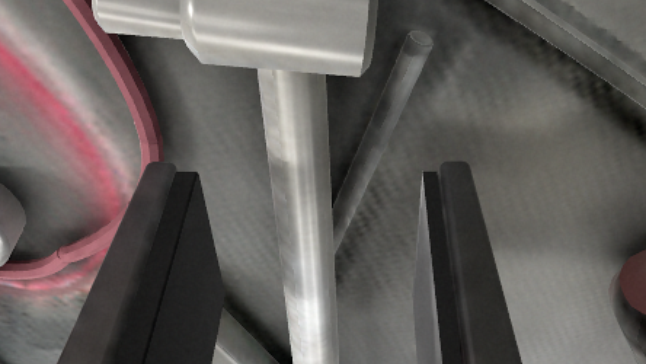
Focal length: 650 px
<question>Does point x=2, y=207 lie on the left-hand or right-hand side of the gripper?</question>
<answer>Point x=2, y=207? left.</answer>
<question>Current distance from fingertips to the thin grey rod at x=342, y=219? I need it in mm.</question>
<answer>approx 16 millimeters</answer>
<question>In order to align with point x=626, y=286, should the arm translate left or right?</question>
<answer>Hmm, right.</answer>
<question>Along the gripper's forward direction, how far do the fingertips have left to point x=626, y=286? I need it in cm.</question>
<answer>0.8 centimeters forward.</answer>
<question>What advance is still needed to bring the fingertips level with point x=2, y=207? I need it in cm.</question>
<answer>1.1 centimeters along the approach axis.</answer>
